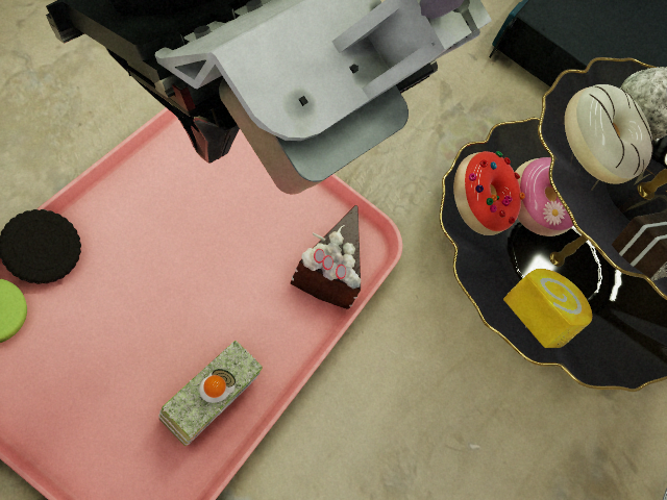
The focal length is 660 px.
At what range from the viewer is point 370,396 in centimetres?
47.7

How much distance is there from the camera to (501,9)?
71.5cm

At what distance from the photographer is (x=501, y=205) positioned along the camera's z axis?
53.4 centimetres

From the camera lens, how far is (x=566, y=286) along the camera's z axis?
519mm

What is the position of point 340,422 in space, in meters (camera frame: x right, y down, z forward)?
(0.005, 0.121, 0.462)

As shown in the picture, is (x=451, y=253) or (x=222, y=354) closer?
(x=222, y=354)

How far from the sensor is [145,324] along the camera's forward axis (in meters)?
0.451

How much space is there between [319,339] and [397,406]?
0.075m

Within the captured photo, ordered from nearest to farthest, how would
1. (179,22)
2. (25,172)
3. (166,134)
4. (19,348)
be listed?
(179,22) < (19,348) < (25,172) < (166,134)

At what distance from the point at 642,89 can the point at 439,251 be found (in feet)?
0.635

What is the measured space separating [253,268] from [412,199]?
0.520 feet

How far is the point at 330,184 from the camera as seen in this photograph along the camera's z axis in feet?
1.767

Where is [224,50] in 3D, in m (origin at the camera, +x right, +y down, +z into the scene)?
(-0.028, -0.051, 0.168)

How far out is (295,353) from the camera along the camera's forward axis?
0.471 metres

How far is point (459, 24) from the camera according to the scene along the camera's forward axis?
0.166 meters

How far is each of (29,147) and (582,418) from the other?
0.471 m

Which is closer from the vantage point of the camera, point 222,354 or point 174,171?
point 222,354

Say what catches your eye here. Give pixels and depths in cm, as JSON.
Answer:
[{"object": "black round cookie", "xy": [35, 253], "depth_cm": 44.0}, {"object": "round red pastry", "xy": [491, 201], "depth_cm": 52.1}, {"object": "white donut", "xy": [595, 127], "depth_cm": 43.8}, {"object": "brown chocolate cake slice", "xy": [324, 274], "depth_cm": 47.2}, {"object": "yellow dessert", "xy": [544, 299], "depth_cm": 49.8}, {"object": "green cake", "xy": [195, 417], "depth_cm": 40.2}]
